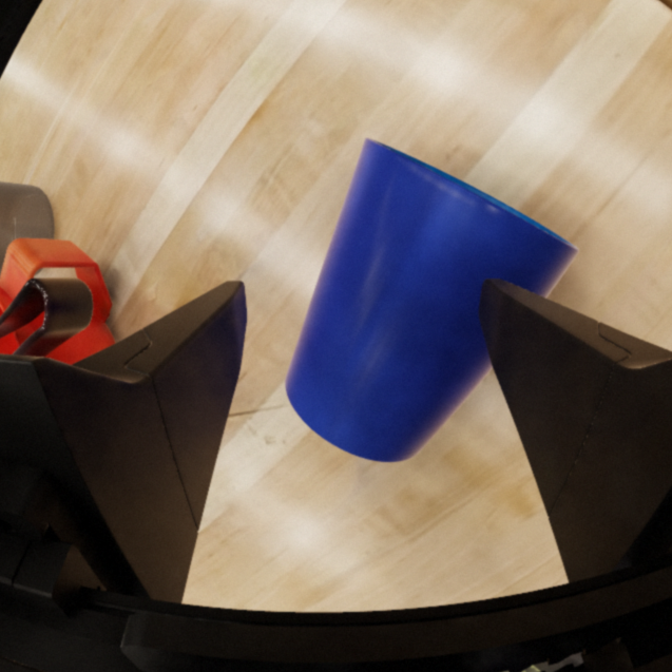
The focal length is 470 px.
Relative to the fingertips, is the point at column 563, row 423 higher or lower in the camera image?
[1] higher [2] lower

2

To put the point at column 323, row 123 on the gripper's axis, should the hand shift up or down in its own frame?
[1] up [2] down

1

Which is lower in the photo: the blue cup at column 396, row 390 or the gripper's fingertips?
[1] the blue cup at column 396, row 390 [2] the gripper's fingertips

1

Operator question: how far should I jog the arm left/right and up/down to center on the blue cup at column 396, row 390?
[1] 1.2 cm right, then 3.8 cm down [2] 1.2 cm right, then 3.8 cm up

1

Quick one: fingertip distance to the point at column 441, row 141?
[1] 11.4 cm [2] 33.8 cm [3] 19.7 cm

1

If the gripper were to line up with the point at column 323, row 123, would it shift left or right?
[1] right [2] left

2

